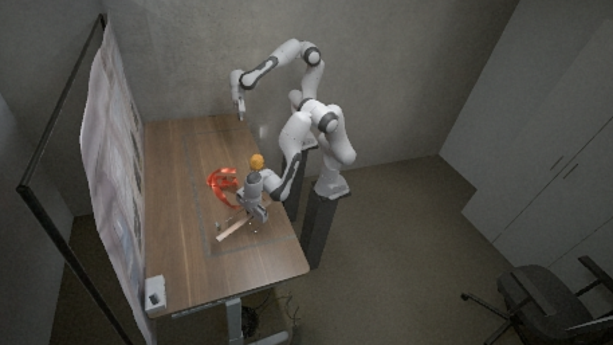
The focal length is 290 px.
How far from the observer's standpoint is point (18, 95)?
175.2 centimetres

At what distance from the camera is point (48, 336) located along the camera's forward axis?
180.0cm

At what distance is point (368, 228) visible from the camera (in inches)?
110.63

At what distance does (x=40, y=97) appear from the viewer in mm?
1802

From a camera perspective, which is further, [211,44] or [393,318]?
[393,318]

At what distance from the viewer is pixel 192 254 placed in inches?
55.98

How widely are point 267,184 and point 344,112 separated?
168.2cm

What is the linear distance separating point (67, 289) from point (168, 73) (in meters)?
1.674

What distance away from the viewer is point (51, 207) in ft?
6.900

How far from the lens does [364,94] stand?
2.772m

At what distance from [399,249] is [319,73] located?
68.66 inches

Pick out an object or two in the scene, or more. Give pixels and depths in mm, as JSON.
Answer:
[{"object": "white box", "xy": [157, 298], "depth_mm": 1204}, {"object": "red ribbon", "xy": [220, 171], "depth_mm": 1860}]

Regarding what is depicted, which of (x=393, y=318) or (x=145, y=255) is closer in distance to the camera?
(x=145, y=255)

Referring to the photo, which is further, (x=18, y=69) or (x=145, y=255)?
(x=18, y=69)

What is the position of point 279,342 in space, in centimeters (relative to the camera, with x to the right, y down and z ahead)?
(-18.1, 112.9, 195.4)

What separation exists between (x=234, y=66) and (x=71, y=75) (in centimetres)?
127.3

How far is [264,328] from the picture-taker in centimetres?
203.5

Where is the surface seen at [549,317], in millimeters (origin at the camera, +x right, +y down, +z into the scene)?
(1508, 900, 1875)
